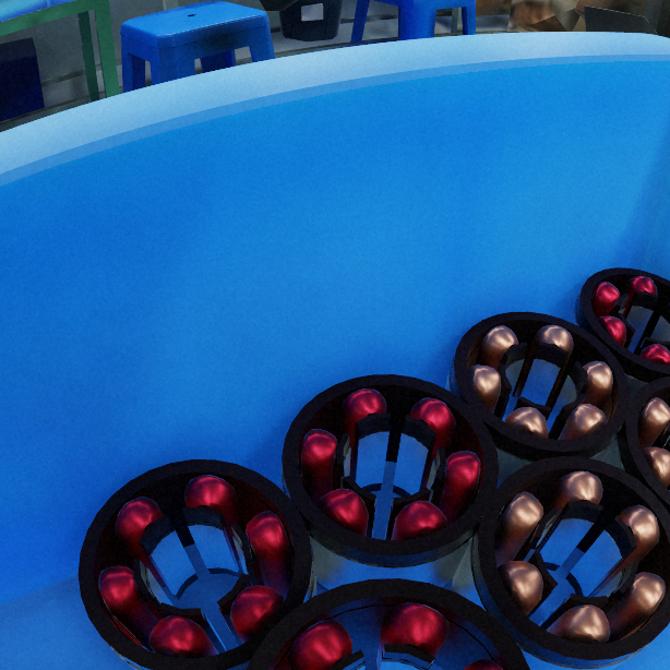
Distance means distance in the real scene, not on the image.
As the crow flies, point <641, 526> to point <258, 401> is 66mm.
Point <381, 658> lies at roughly 63mm from the camera.
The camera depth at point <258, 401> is 95mm.
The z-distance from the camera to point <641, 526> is 79mm.
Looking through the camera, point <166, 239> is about 70mm away.
